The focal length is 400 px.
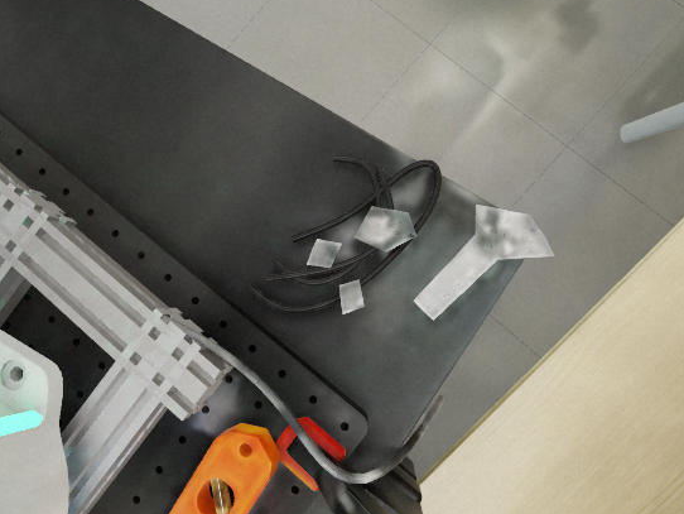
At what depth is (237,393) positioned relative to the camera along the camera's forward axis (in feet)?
0.83

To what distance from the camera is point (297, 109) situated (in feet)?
0.93

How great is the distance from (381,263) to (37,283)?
0.731 feet

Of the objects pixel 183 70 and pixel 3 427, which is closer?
pixel 3 427

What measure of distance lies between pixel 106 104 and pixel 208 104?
82 mm

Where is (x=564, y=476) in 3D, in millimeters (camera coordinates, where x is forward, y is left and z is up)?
(355, -197, -195)

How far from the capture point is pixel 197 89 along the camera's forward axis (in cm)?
29.3

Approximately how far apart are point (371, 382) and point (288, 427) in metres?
0.06

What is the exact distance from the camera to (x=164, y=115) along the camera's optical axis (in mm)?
293

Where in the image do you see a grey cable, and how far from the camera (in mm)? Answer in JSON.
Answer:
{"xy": [302, 435], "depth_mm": 221}

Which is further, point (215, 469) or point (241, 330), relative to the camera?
point (241, 330)

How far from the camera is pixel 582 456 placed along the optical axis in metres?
0.36

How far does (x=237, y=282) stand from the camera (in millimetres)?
274

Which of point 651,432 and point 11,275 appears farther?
point 651,432

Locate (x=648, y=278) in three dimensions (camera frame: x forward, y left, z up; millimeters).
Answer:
(369, -272, -20)

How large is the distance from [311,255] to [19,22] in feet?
1.00

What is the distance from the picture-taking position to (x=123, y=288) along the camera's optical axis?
0.24 meters

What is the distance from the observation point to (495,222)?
0.26 metres
